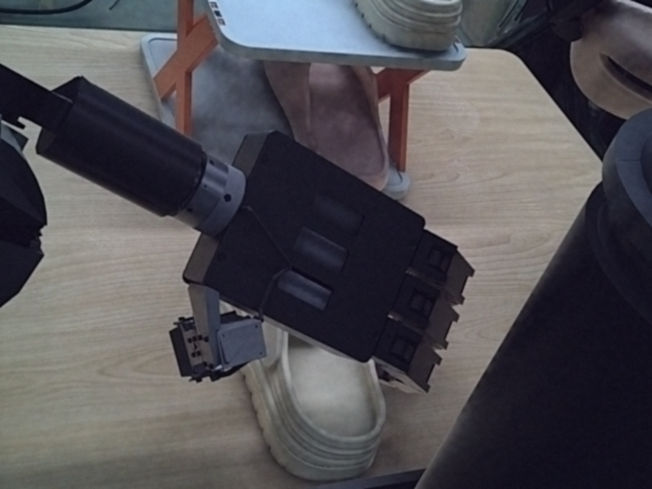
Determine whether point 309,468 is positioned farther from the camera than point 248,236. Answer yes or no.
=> Yes
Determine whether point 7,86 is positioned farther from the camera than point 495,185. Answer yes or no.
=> No
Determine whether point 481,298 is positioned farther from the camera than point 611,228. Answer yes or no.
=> Yes
